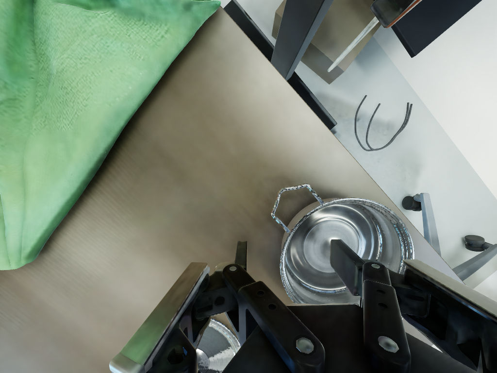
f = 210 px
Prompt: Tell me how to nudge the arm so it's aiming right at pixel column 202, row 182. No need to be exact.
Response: 7 centimetres left, 5 centimetres up

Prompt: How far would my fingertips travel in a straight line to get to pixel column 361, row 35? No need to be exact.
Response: 24 centimetres

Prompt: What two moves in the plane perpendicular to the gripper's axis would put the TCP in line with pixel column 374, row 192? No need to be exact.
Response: 8 centimetres right, 4 centimetres up

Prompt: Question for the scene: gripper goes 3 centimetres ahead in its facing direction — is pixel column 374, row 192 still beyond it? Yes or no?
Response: no

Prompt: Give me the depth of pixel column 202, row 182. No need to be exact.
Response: 17 centimetres

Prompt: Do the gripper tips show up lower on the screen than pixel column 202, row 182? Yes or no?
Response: yes

